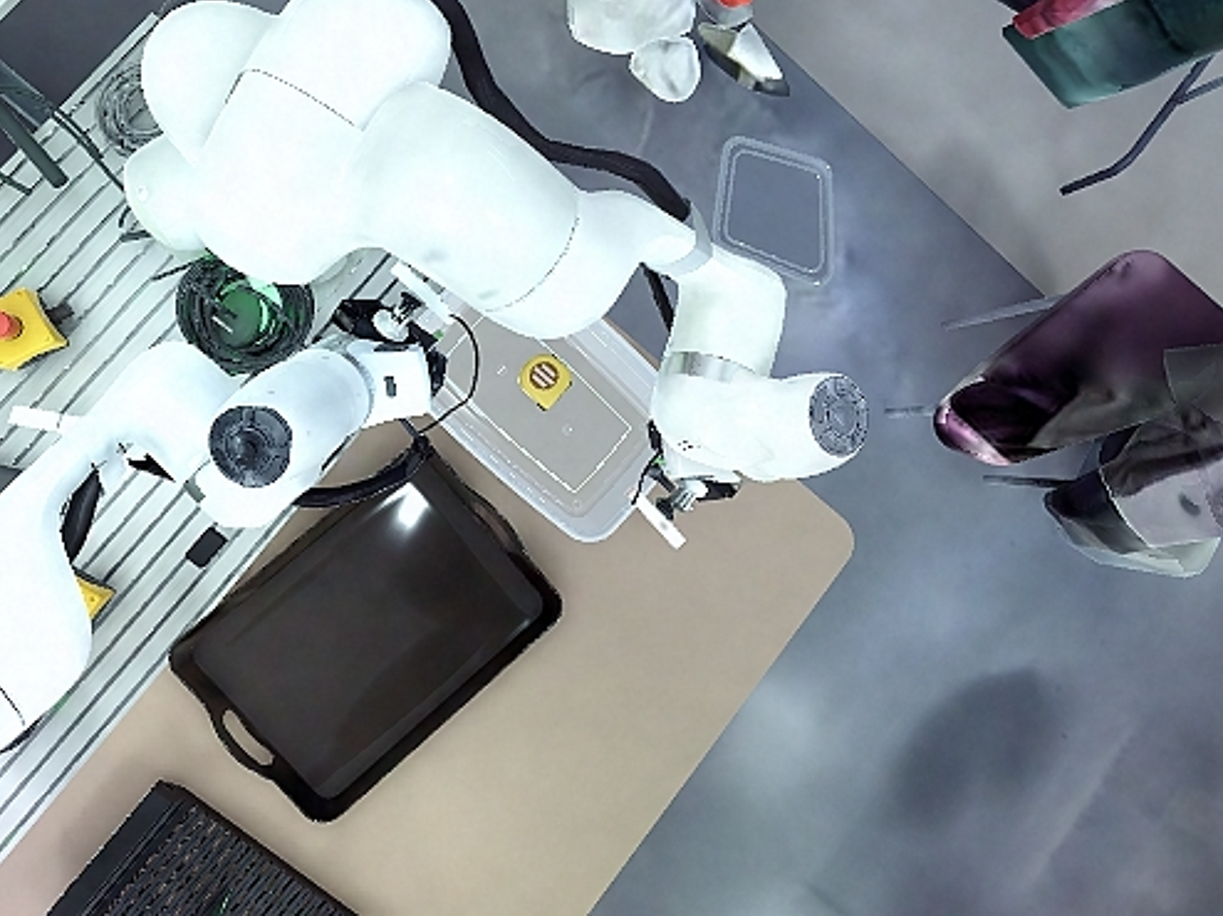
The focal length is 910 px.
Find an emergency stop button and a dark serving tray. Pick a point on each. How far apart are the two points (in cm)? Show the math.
Emergency stop button: at (11, 342), depth: about 111.6 cm
Dark serving tray: at (394, 583), depth: about 111.6 cm
Gap across the image: about 55.3 cm
Depth gap = 111.6 - 111.6 = 0.0 cm
Total distance = sqrt(gap across the image^2 + depth gap^2) = sqrt(55.3^2 + 0.0^2) = 55.3 cm
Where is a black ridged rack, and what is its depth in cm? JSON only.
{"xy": [137, 847], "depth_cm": 102.1}
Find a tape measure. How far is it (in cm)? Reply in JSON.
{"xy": [538, 375], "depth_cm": 111.8}
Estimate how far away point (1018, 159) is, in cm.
227.4
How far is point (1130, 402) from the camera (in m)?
1.591
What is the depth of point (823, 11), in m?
2.194
